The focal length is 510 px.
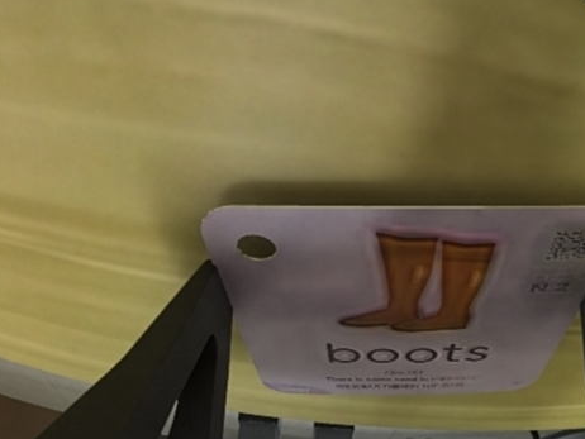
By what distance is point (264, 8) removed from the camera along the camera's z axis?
69mm

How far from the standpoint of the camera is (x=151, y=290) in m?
0.129

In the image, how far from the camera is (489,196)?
3.58 inches

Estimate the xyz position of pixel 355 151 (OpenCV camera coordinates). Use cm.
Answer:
(1.1, -1.2, 8.7)

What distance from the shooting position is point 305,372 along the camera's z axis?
5.24 inches

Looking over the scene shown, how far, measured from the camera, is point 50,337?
0.163 metres

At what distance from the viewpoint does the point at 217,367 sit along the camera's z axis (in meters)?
0.100

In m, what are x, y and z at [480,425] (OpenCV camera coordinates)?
(0.074, 0.086, 0.187)

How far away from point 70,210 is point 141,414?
0.058 metres

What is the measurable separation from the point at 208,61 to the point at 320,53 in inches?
0.70

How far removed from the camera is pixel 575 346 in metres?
0.133

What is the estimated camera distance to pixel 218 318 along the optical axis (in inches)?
4.00

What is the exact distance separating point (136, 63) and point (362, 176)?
44mm

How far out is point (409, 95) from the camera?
0.251 ft

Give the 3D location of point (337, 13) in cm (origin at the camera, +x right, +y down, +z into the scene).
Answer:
(0.6, -2.9, 6.8)

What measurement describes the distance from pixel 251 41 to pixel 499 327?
82 millimetres

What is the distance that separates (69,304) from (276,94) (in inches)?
3.97

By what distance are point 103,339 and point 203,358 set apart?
0.240ft
